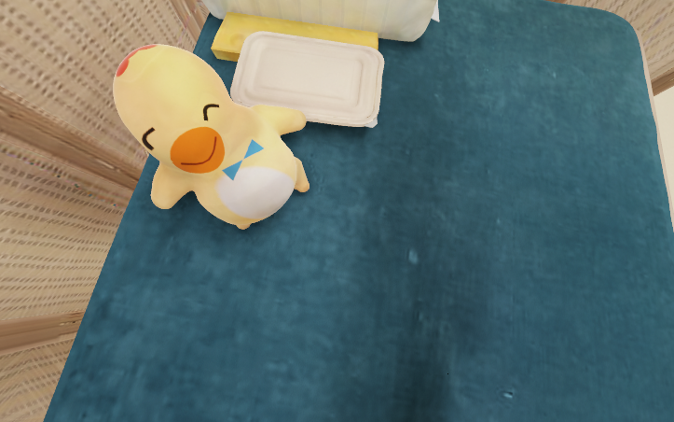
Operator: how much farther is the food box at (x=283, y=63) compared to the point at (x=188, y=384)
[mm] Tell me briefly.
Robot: Looks like 68 mm.
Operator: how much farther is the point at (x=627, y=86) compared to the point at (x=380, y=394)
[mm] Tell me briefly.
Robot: Looks like 114 mm.
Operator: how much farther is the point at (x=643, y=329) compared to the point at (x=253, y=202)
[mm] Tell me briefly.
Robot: Looks like 58 mm.
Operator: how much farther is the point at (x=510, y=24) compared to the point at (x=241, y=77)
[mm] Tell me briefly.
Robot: Looks like 83 mm.
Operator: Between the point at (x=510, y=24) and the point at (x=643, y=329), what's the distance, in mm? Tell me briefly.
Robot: About 468 mm, straight-line.
